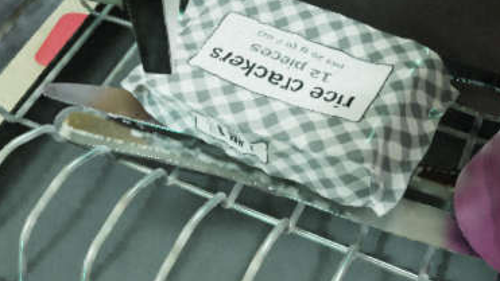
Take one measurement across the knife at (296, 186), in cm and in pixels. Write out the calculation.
True size ≈ 20.1 cm
Endpoints: (55, 117), (464, 235)
Apparent size = √((464 − 55)² + (235 − 117)²) = 426 px
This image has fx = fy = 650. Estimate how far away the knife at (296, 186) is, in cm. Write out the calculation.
Depth = focal length × true size ÷ apparent size = 650 × 20.1 ÷ 426 = 30.7 cm
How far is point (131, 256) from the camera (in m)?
0.329
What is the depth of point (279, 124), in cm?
27.3
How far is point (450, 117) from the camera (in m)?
0.364
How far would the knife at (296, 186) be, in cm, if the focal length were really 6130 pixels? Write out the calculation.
Depth = focal length × true size ÷ apparent size = 6130 × 20.1 ÷ 426 = 289.2 cm
